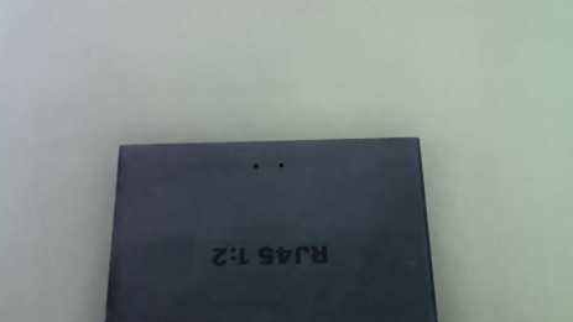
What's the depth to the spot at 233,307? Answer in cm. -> 12.8
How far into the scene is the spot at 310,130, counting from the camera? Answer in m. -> 0.163
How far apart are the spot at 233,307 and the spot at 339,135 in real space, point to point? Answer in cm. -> 5.0
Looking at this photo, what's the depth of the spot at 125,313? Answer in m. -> 0.128
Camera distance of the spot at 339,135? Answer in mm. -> 162
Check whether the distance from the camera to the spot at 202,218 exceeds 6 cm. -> Yep
